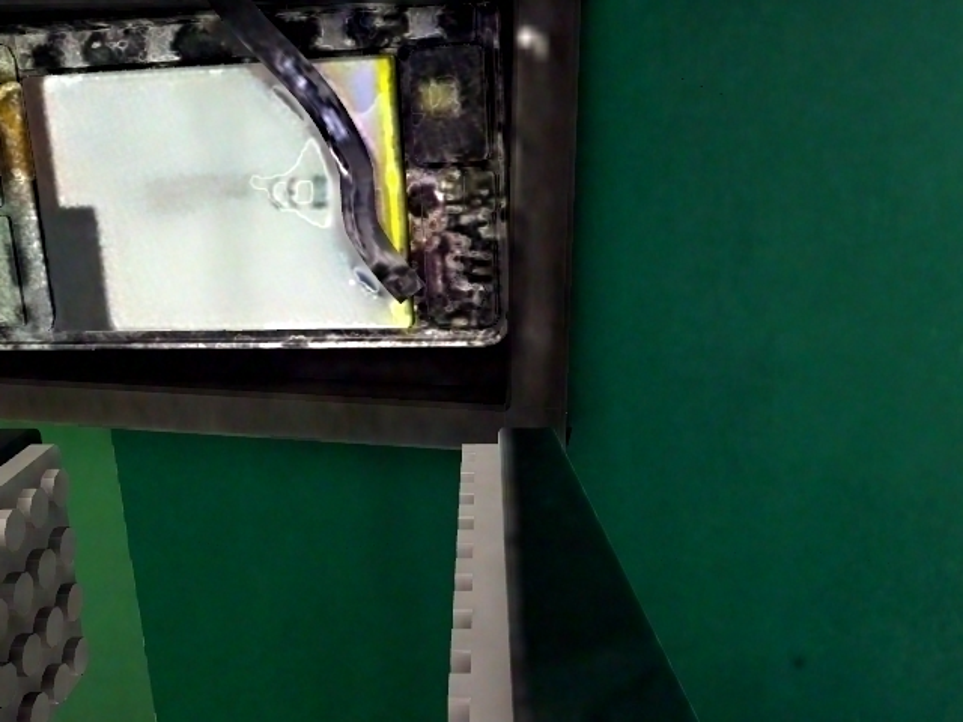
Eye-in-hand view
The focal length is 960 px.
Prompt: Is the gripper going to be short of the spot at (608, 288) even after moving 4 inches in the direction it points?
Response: yep

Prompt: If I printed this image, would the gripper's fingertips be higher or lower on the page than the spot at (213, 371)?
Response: The gripper's fingertips are lower in the image.

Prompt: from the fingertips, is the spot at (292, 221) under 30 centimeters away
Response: yep

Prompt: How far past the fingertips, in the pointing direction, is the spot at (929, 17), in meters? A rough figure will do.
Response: 0.14 meters ahead.

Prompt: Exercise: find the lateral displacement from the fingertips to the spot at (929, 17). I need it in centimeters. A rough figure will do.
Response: 11 centimeters to the right, roughly.

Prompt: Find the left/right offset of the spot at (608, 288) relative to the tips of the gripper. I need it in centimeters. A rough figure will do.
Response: 5 centimeters to the right, roughly.

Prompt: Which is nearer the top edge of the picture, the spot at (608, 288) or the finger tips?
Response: The spot at (608, 288) is nearer the top of the picture than the finger tips.

